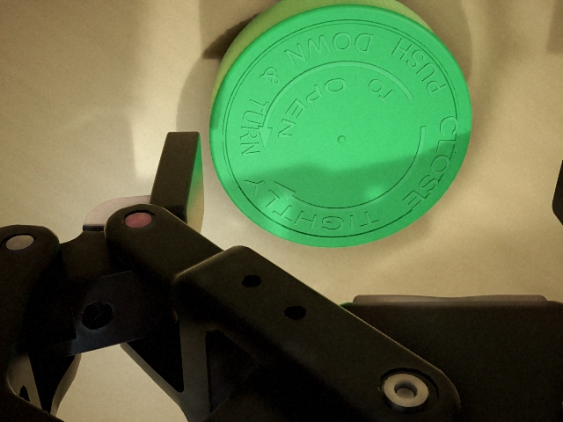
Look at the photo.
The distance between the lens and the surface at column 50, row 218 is 0.20 metres.
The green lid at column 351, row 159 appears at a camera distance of 0.18 metres.
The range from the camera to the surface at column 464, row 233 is 0.22 metres.
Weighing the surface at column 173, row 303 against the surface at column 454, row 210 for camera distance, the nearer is the surface at column 173, row 303.
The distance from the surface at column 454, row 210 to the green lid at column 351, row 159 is 0.05 metres.
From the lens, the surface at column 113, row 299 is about 0.11 metres away.
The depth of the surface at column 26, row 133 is 0.19 metres.
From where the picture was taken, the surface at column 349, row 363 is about 0.08 metres away.
